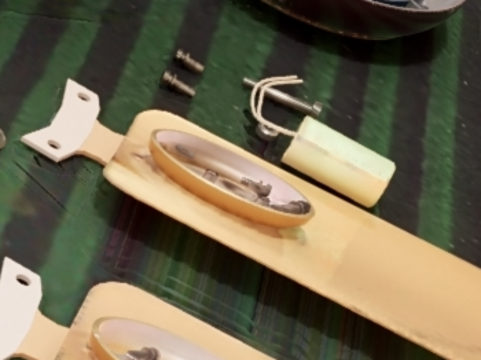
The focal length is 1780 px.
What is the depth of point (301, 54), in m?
1.042
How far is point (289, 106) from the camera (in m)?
0.989
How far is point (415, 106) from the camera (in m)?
1.049
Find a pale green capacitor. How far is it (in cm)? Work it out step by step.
Position in the image: (327, 161)
Edges: (326, 185), (350, 140)
Size in pixels = √((350 - 326)² + (185 - 140)²) = 51 px
Physical size ≈ 2.6 cm
Distance from the camera = focal length × physical size / size in pixels = 1780 × 2.6 / 51 = 90.7 cm
